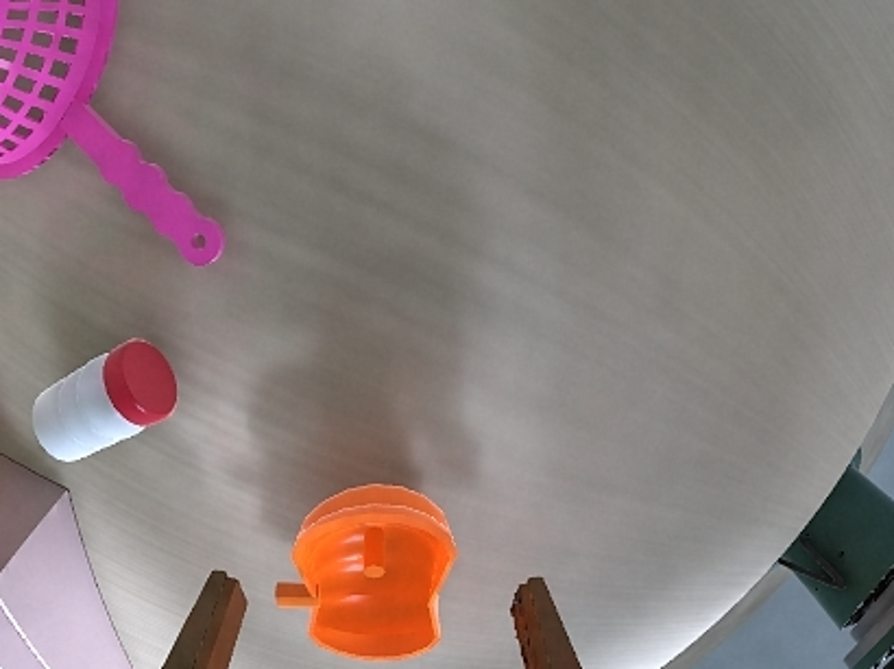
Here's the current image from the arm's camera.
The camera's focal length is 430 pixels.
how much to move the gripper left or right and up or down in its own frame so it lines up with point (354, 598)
0.3 in to the left, 0.9 in down
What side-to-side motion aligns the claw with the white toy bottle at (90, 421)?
2.7 in to the left
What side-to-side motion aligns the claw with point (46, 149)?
3.4 in to the left
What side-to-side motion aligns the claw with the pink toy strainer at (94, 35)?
2.8 in to the left
